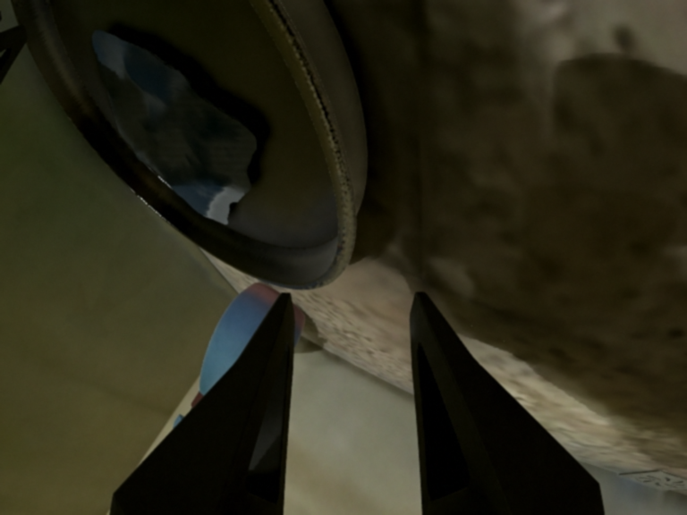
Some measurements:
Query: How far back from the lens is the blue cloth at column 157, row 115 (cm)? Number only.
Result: 15.4
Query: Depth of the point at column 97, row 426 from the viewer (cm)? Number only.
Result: 32.7
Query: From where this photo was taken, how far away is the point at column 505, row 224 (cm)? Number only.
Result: 10.5
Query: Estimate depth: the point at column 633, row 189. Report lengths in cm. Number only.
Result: 6.6
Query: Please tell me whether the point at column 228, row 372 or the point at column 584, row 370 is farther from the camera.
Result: point at column 584, row 370
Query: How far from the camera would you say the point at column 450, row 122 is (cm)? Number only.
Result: 8.7
